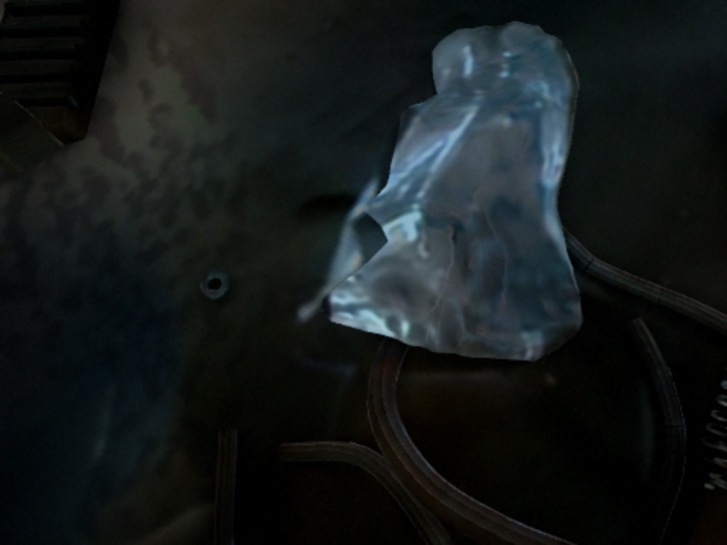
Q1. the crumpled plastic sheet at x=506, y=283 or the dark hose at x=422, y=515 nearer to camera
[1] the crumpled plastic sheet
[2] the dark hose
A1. 2

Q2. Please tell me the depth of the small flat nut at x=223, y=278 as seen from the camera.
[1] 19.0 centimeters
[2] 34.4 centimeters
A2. 2

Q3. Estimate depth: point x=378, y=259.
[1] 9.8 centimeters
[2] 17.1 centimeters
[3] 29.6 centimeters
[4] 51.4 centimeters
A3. 3

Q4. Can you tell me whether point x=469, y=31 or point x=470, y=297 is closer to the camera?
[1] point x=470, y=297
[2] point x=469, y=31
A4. 1

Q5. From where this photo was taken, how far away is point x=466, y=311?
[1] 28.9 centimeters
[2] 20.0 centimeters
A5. 1

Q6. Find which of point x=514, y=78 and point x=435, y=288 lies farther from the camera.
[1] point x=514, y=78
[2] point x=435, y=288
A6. 1

